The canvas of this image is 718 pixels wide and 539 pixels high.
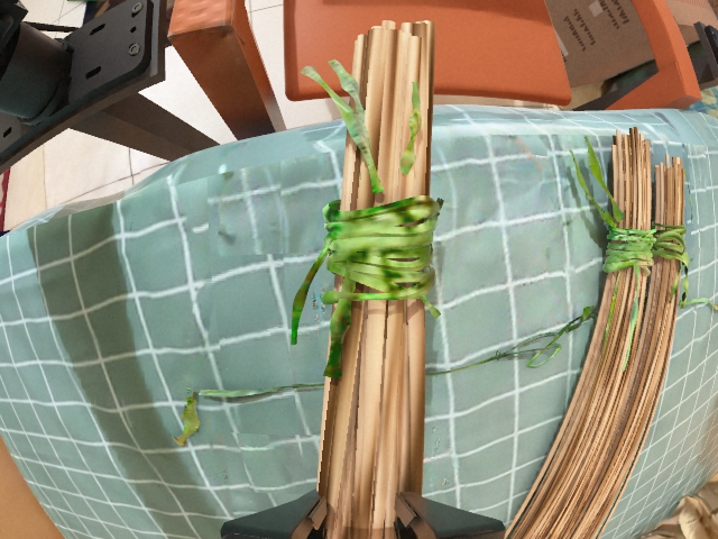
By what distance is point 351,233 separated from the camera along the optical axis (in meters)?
0.09

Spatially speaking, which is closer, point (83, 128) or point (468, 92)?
point (83, 128)

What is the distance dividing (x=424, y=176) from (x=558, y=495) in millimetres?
278

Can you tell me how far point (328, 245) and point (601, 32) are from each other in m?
0.87

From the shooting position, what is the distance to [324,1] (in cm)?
32.3

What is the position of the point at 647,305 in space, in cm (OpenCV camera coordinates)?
(22.5, 2.8, 18.7)

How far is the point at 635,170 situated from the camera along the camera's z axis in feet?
0.52

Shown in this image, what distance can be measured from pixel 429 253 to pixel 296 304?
0.04m

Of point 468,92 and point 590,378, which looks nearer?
point 590,378

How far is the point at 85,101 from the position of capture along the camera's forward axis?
0.505 ft

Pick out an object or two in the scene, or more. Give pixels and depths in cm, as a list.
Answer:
- green strip (189, 422): 19.0 cm
- green binding (361, 235): 9.0 cm
- brown cardboard box (629, 57): 51.0 cm

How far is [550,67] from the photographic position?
34.8cm

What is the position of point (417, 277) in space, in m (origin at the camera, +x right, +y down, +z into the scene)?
(0.017, 0.002, 0.095)

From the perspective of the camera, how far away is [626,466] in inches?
7.85

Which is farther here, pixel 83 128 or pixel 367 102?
pixel 83 128

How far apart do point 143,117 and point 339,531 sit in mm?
383

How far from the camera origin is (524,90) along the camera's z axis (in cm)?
35.3

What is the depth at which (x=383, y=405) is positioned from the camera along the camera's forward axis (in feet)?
0.34
